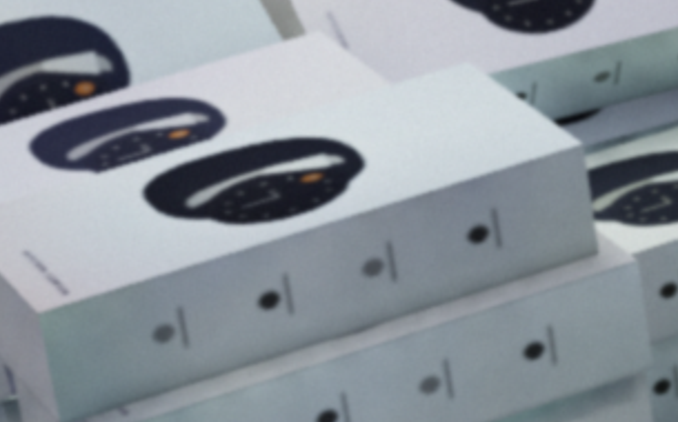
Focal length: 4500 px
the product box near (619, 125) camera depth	1.5 m
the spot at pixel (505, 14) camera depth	1.5 m
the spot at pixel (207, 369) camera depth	1.2 m
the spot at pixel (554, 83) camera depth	1.5 m
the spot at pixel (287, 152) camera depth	1.3 m
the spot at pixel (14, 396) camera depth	1.3 m
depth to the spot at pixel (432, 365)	1.2 m
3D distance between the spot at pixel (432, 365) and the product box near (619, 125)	0.3 m
